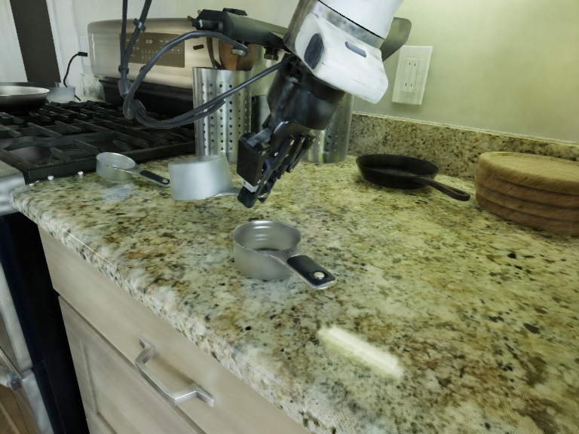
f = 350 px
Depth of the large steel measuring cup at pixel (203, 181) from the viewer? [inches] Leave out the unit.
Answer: 17.4
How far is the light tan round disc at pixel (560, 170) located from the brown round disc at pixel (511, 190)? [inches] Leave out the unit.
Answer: 3.9
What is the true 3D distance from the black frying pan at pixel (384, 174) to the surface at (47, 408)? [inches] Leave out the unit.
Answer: 31.3
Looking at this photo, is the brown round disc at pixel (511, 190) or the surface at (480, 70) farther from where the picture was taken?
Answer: surface at (480, 70)
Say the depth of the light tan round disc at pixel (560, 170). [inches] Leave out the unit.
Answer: 21.4
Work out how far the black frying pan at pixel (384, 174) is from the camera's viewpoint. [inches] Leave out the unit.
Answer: 24.5
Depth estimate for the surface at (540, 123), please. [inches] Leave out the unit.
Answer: 25.4
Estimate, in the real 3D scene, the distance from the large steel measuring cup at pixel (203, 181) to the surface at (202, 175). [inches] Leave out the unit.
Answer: 0.3
